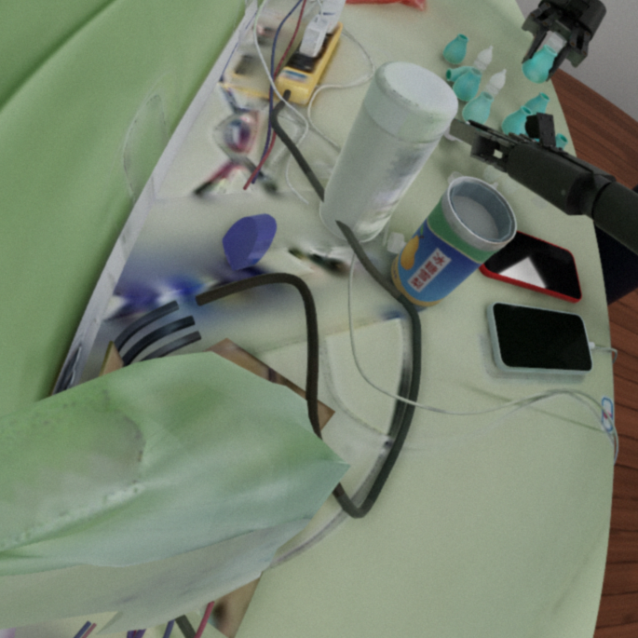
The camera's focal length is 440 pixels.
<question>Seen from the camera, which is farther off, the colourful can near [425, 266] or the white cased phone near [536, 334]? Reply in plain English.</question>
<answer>The white cased phone is the more distant one.</answer>
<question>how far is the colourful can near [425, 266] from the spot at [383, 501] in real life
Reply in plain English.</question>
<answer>Roughly 198mm.</answer>
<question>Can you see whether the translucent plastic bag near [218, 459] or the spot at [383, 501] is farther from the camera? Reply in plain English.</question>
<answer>It would be the spot at [383, 501].</answer>
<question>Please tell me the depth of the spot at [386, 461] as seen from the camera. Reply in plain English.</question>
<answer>Roughly 343mm.</answer>
